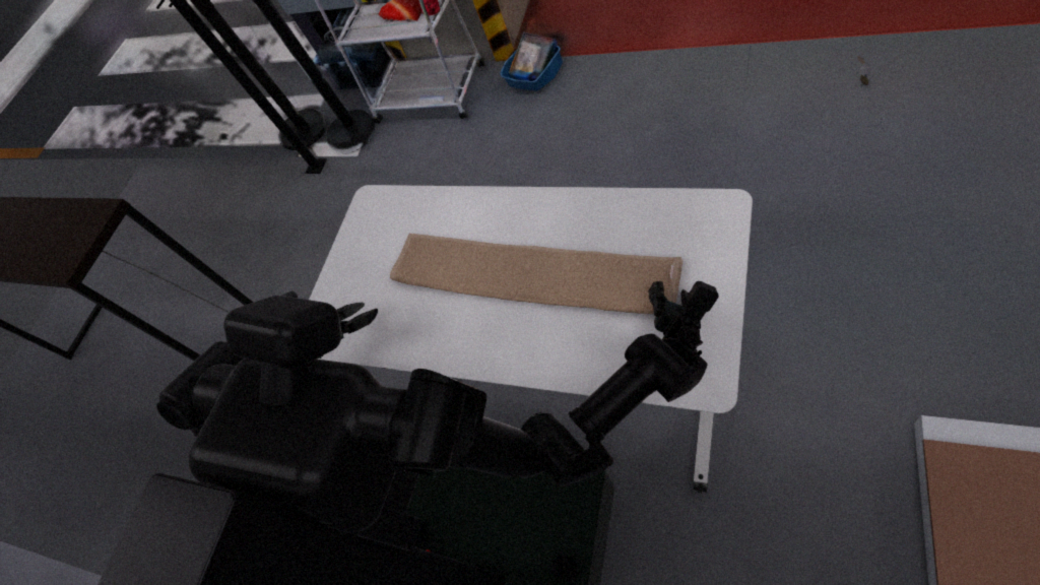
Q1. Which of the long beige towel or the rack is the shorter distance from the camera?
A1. the long beige towel

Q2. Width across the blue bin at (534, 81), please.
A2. about 0.26 metres

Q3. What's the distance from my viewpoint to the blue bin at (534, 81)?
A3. about 3.03 metres

